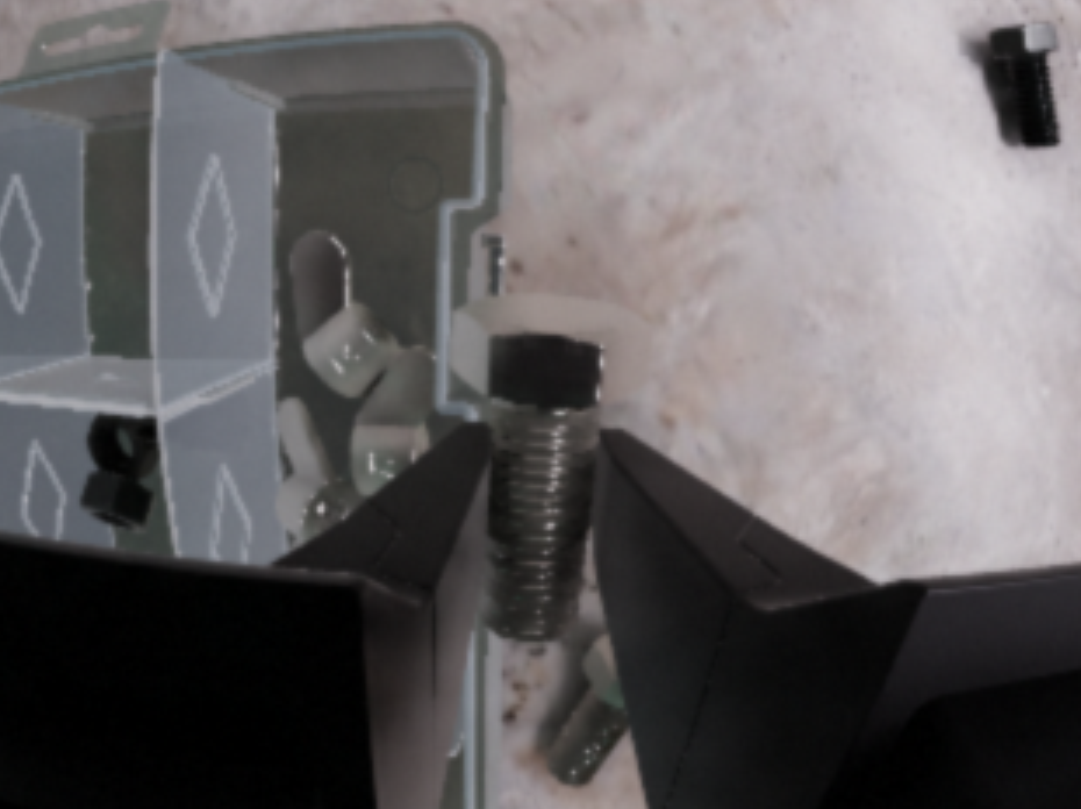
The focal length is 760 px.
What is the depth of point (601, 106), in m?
0.18
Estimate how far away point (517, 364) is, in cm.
9.0
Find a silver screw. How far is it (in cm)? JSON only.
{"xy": [528, 563], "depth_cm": 10.2}
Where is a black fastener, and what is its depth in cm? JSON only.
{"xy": [120, 507], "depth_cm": 19.1}
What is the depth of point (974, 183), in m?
0.17
